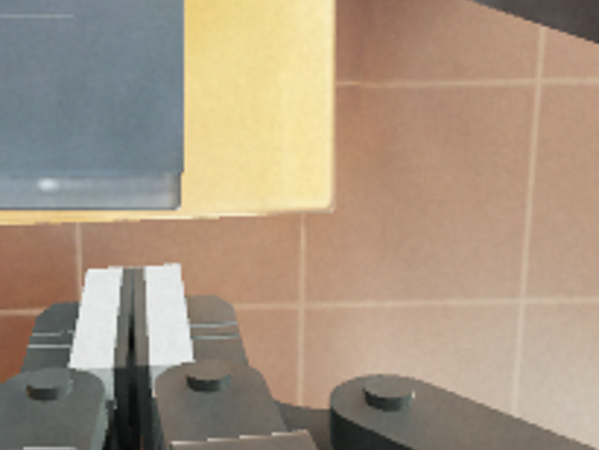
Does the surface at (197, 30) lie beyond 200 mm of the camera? yes
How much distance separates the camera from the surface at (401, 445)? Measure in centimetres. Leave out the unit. 10.3
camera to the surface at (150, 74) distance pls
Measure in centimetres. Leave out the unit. 27.0
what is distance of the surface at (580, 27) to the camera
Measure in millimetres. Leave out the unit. 681
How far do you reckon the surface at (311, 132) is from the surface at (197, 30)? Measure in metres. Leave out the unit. 0.069
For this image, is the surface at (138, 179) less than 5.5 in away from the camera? no
